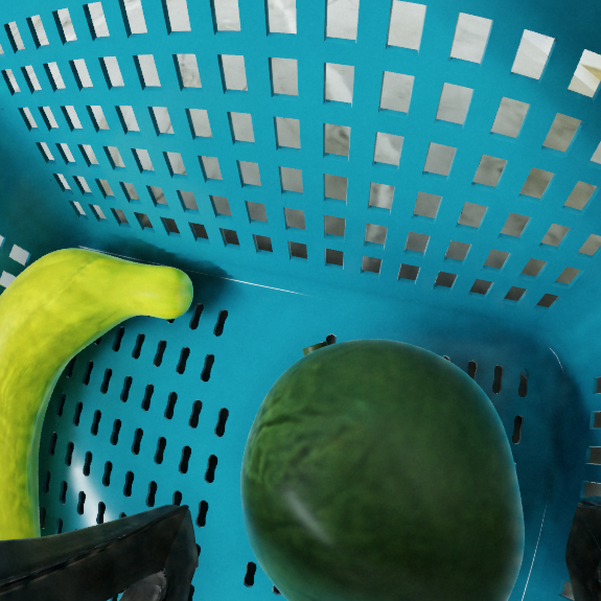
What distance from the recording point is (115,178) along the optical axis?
10.7 centimetres

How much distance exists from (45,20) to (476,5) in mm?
90

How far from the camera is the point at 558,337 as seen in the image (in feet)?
0.353

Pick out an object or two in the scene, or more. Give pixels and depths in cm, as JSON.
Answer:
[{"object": "dark green fruit", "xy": [432, 552], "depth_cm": 5.3}, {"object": "yellow banana", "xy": [8, 369], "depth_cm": 10.2}]

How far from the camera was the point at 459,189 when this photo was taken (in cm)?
7.6

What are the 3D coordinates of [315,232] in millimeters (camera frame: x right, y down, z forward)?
(4, -18, 103)

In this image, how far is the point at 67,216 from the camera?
5.26 inches

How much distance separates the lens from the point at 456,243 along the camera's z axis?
13.2 centimetres

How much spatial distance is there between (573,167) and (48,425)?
0.177m

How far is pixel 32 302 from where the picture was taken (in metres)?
0.103

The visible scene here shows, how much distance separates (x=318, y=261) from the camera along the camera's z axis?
114mm

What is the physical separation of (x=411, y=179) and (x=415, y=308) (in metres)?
0.052

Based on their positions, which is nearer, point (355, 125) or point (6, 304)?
point (355, 125)

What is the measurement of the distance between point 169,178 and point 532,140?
0.287 ft

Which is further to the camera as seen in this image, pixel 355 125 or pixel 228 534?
pixel 228 534

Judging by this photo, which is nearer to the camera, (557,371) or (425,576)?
(425,576)

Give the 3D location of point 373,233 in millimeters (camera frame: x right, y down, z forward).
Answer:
(25, -23, 136)

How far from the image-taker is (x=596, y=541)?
5.0 centimetres
